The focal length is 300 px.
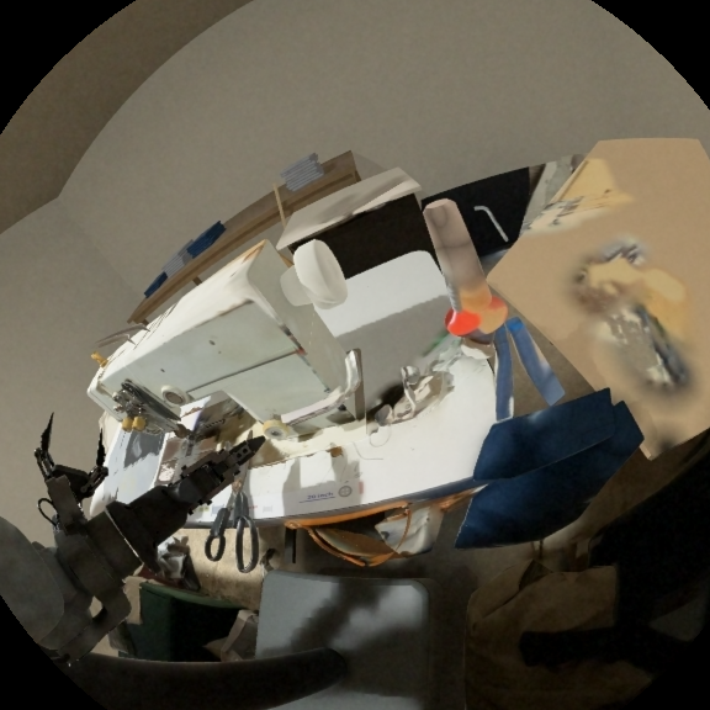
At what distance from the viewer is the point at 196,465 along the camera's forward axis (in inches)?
9.47

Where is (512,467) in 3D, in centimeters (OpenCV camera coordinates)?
(15.8, 11.3, 25.3)

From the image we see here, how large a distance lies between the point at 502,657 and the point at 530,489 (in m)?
0.491

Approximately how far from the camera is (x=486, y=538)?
30.2cm

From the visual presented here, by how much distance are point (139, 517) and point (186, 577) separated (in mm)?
1583

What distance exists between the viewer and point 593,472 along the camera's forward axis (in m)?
0.250

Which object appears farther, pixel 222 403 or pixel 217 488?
pixel 222 403

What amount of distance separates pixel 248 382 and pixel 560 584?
70.7 cm

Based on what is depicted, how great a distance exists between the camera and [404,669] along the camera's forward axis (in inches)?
16.84

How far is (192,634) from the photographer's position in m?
0.616

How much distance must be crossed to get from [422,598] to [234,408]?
653mm

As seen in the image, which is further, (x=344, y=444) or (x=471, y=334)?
(x=344, y=444)

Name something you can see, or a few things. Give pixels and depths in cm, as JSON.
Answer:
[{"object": "white sewing machine handwheel", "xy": [324, 279], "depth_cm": 28.1}, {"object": "dark blue cloth", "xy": [566, 475], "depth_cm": 25.9}, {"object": "orange trimmed bag", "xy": [397, 529], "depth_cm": 39.4}, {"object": "blue fabric strips", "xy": [540, 366], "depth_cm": 29.4}, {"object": "dark grey scissors", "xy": [222, 517], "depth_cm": 36.5}]

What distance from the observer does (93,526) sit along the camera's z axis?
15.1 centimetres

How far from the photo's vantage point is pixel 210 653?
23.81 inches

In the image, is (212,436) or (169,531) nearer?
(169,531)

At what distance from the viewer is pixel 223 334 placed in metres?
0.297

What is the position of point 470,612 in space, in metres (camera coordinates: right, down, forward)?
(0.275, 0.621, 0.485)
